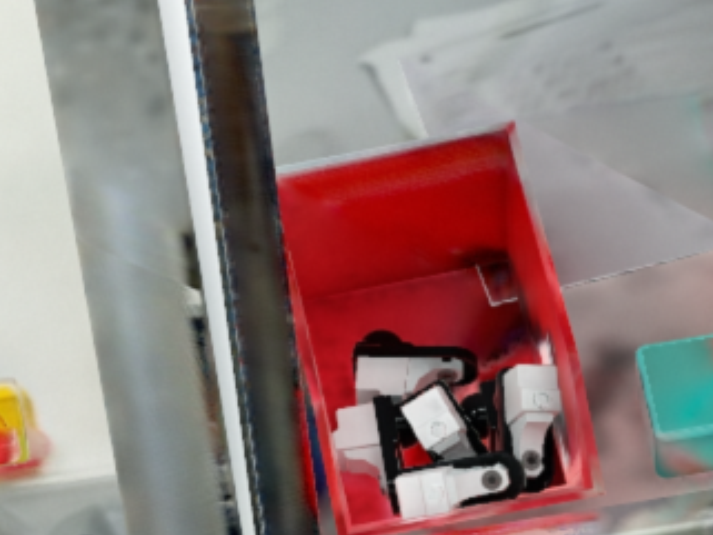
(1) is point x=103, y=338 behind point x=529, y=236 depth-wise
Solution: no
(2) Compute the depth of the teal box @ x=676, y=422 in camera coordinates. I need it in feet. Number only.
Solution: 7
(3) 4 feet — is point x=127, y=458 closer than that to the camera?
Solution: no
